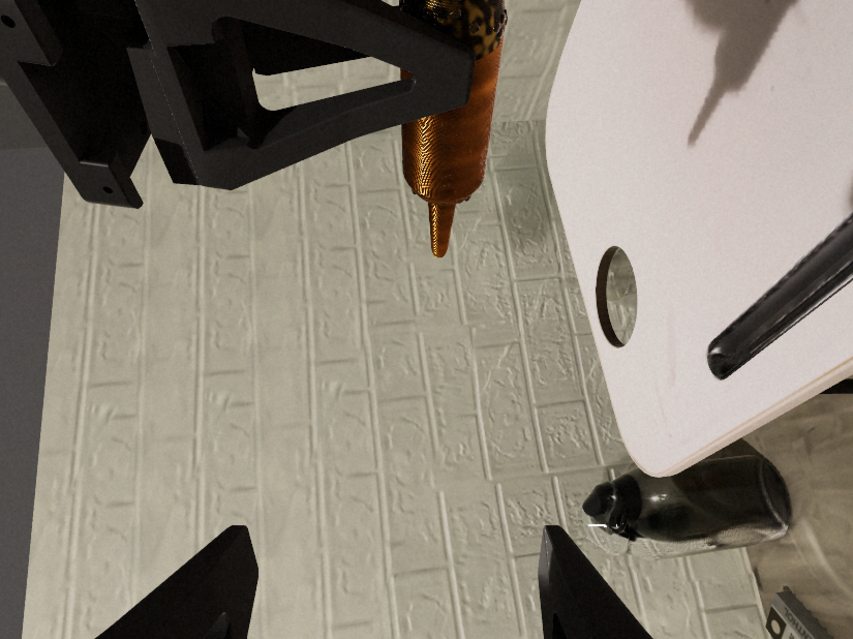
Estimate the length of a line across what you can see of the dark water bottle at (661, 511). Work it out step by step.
Actual size ≈ 22.7 cm
Edge pixels: (595, 522), (785, 492)
Size in the image = √((785 - 595)² + (522 - 492)²) = 192 px
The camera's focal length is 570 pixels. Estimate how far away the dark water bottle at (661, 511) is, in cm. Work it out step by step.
Distance from the camera = focal length · actual size / size in the image = 570 · 22.7 / 192 = 67.4 cm
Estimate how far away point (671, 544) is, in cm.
65.7
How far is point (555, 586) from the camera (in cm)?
9.3
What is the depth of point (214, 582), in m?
0.090
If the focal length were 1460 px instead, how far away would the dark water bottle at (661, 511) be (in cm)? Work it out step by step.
Distance from the camera = focal length · actual size / size in the image = 1460 · 22.7 / 192 = 172.6 cm
